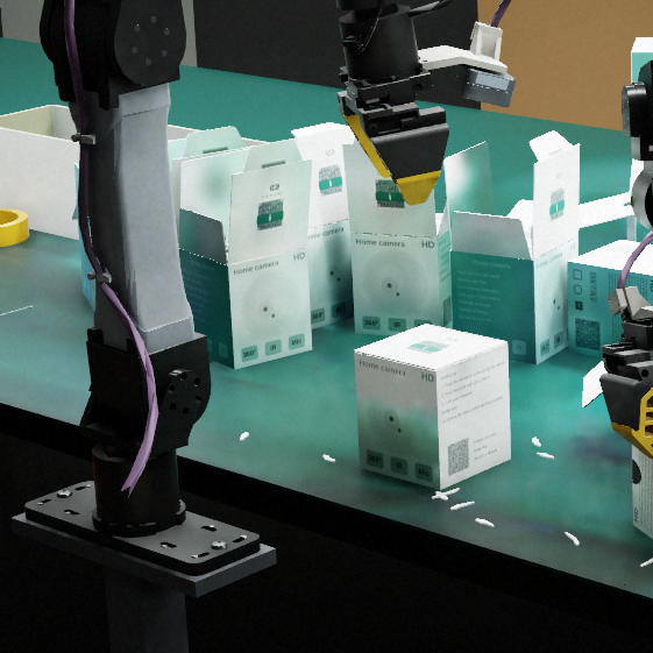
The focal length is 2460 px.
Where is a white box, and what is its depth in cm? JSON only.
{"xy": [254, 186], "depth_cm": 219.1}
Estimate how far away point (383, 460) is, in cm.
195.9
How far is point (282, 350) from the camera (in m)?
2.27
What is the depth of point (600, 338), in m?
2.23
